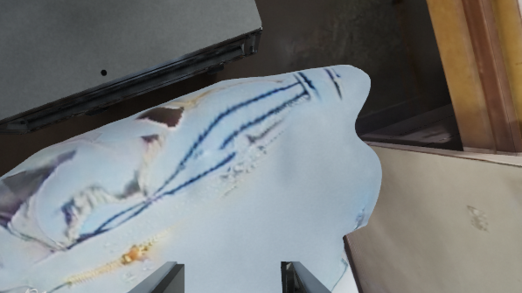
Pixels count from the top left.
(1) If the gripper were to line up with the point at (37, 242), would it shift left or right?
Solution: Left
(2) How much more must the gripper move forward for its fingers to be level with the point at (37, 242)? A rough figure will do. Spell it out.
Solution: Two inches
